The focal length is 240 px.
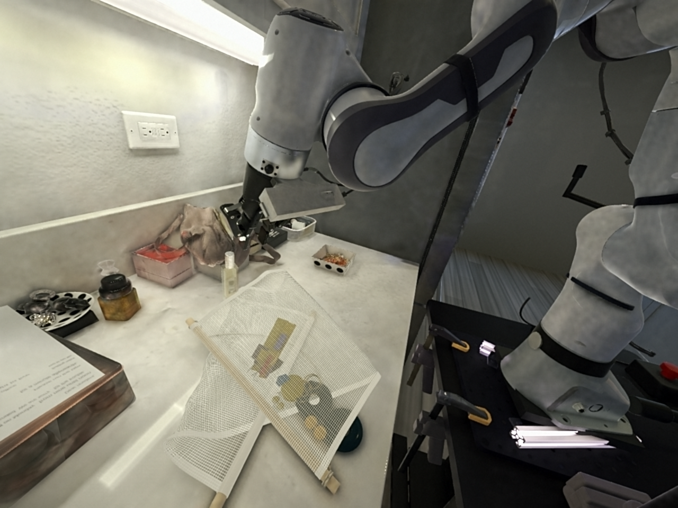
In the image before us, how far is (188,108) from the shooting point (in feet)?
1.942

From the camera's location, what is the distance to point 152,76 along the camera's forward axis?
502 mm

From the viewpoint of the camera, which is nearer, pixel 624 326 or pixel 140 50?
pixel 624 326

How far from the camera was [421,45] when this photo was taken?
24.81 inches

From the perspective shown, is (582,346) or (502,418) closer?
(582,346)

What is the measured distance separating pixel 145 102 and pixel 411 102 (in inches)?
22.31

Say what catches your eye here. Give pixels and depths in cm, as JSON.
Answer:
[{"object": "brown box", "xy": [49, 442], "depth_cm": 25.4}, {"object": "brown fabric bag", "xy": [214, 230], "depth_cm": 57.9}, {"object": "translucent organizer", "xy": [294, 233], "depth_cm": 82.8}]

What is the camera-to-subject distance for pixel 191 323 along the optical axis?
41.2 cm

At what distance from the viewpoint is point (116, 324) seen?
17.30 inches

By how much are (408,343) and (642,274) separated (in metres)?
0.793

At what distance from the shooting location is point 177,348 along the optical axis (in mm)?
417

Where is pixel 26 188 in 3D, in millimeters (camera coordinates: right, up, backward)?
(-500, 105, -389)

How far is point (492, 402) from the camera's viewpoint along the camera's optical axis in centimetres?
51.1

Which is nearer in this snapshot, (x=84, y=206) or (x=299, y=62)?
(x=299, y=62)

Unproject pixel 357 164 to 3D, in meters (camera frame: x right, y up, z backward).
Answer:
(0.020, 0.095, -0.259)

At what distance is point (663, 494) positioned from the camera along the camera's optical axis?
12.62 inches

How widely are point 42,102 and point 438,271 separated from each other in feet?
3.244

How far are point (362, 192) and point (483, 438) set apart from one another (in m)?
0.704
